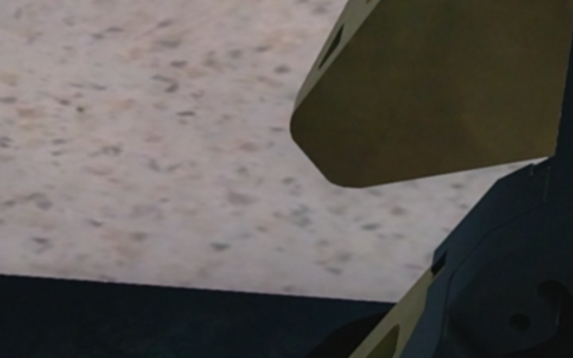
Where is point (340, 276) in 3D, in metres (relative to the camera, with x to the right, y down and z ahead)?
(0.008, 0.014, 0.580)

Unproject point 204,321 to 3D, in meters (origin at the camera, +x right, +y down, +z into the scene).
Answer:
(-0.012, 0.020, 0.557)

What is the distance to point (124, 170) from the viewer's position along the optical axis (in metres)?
0.601

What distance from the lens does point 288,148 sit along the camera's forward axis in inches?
23.84

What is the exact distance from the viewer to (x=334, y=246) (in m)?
0.585

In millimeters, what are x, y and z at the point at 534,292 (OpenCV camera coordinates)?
(27, 12, 420)

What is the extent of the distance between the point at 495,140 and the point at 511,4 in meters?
0.023

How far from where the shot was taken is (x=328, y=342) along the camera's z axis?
0.553 m

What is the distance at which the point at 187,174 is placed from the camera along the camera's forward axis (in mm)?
600

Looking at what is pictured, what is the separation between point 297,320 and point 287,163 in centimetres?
5.1

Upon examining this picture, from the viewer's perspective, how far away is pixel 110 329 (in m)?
0.556

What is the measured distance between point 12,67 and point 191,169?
0.040 meters

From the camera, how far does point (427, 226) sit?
0.589 meters

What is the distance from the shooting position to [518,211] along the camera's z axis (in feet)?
1.403

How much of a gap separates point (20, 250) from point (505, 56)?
8.7 centimetres

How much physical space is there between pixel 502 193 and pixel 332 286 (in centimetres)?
14.6

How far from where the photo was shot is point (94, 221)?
59.1 cm
